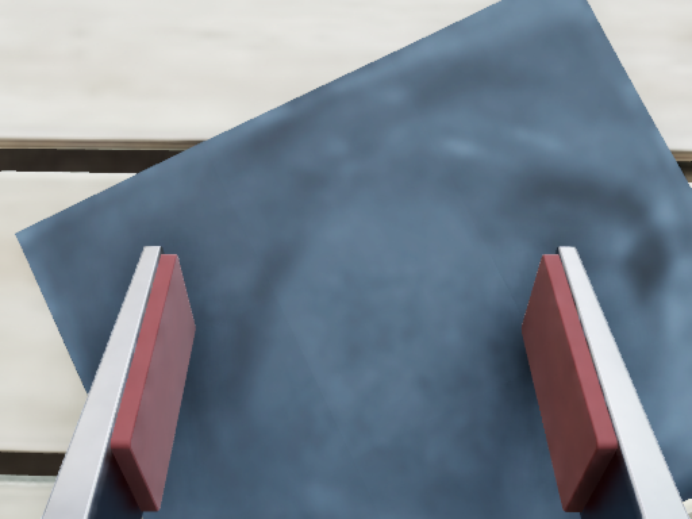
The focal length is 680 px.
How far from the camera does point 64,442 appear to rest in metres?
0.149

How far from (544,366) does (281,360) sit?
55 millimetres

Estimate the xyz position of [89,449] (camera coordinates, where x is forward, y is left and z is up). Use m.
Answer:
(0.101, 0.038, -0.028)

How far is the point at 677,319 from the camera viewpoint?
0.485 ft

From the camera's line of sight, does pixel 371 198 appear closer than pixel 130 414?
No

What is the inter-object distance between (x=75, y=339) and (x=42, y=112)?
5.3cm

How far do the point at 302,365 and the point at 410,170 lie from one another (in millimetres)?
50

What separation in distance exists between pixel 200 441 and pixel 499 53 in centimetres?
10.9

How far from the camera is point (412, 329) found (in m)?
0.149

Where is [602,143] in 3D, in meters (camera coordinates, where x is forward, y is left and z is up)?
(0.153, -0.058, 0.026)

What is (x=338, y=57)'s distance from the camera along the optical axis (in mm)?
157

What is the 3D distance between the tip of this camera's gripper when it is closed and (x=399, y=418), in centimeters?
3.0

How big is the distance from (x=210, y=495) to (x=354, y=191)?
0.073 meters

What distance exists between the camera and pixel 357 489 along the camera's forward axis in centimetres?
14.5

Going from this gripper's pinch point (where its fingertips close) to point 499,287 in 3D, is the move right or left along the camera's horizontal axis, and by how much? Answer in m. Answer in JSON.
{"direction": "right", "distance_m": 0.031}

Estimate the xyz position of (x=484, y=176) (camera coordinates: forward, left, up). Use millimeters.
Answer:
(153, -31, 19)

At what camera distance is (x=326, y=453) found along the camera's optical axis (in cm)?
14.7

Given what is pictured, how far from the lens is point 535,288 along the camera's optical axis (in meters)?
0.136

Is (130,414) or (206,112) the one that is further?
(206,112)

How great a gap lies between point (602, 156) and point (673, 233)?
0.023 m

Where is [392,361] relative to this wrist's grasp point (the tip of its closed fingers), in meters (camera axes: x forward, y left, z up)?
(0.009, -0.007, -0.016)

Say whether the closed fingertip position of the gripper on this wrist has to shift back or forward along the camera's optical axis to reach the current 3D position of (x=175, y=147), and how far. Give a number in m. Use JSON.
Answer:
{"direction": "forward", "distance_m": 0.023}

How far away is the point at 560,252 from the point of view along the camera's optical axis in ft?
0.428

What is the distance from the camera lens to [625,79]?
154mm

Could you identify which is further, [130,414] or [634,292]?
[634,292]
